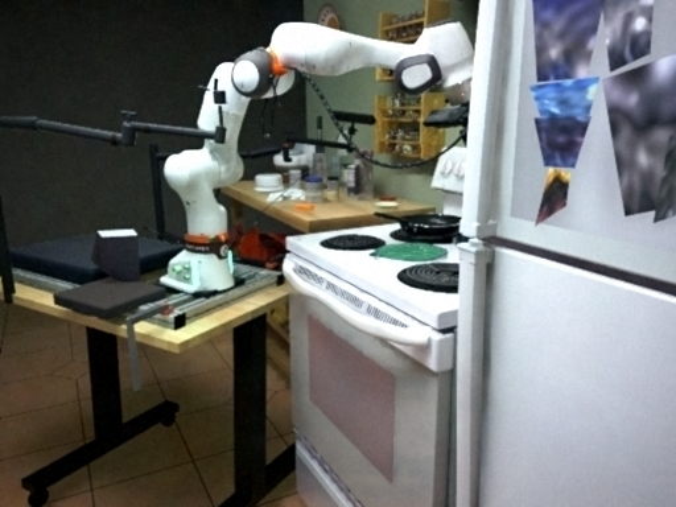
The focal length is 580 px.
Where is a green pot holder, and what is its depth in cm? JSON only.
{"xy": [405, 248], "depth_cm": 158.0}
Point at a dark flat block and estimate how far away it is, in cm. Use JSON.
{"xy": [127, 297], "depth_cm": 152.2}
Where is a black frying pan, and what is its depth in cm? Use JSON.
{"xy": [452, 222], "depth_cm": 183.2}
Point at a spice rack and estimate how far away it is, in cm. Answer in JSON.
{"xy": [394, 135], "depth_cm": 230.9}
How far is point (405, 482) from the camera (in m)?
1.308
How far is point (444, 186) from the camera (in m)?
1.910
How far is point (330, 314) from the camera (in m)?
1.557
